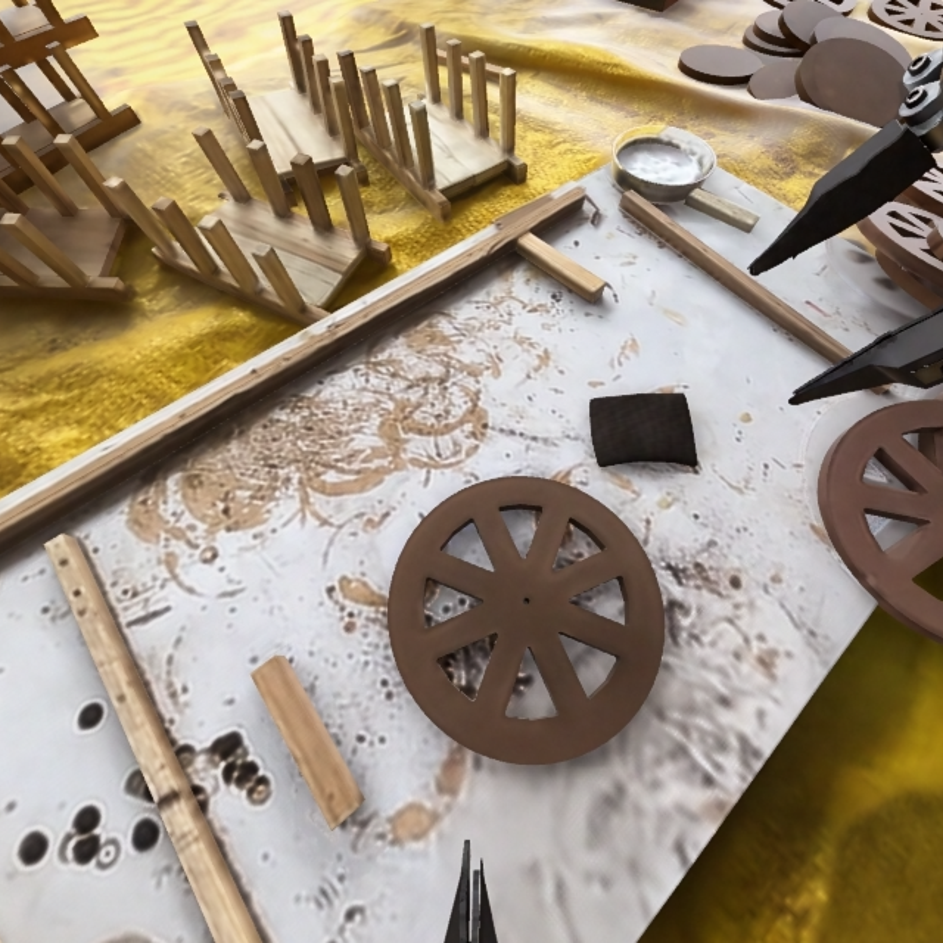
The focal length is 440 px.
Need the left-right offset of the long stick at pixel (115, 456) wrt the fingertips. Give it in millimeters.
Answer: left 188
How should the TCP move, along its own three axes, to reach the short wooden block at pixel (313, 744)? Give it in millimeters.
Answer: left 66, down 28 and forward 63
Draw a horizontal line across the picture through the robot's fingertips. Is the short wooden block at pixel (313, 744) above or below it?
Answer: above
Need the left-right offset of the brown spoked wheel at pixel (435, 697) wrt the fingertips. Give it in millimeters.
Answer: left 17
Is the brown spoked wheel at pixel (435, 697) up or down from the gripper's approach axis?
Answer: down
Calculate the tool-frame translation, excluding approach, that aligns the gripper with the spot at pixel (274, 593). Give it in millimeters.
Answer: left 99 and up 18
